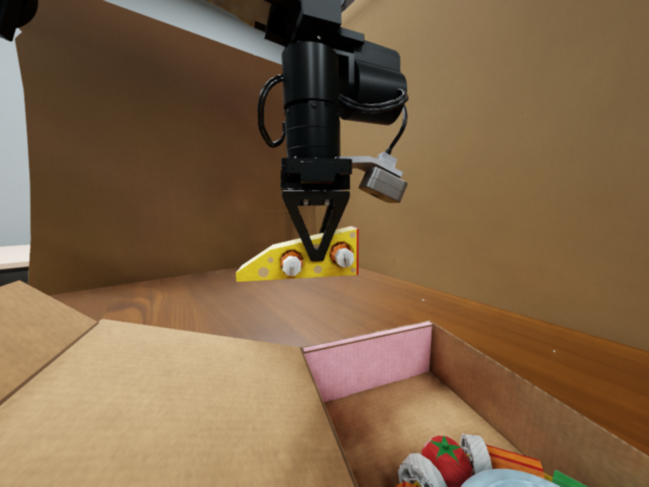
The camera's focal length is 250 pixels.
Looking at the point at (261, 9) and the point at (212, 173), the one further back is the point at (212, 173).
The estimated distance from the point at (322, 106) to the point at (261, 9) is 10 centimeters.
Measured from the camera, the point at (265, 33) is 25 centimeters away.
Seen from the camera, the point at (404, 240) lies at a depth of 69 centimeters.
